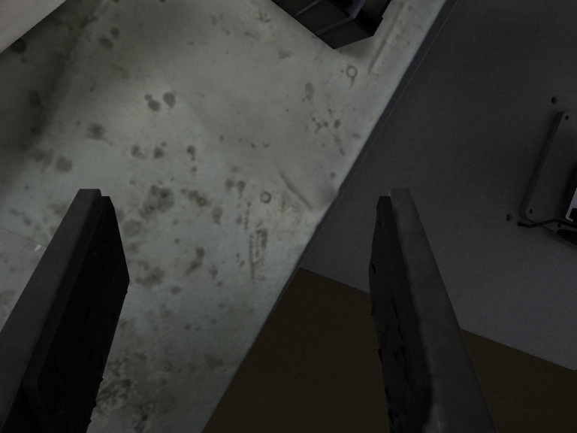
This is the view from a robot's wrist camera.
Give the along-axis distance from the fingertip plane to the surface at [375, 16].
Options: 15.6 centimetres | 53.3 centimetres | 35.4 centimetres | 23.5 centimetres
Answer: 23.5 centimetres
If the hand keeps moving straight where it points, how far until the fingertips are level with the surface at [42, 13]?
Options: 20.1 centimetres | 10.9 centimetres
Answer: 20.1 centimetres
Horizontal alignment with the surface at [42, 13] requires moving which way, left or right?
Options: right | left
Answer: left
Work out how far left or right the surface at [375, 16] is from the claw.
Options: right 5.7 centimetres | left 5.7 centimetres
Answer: right 5.7 centimetres
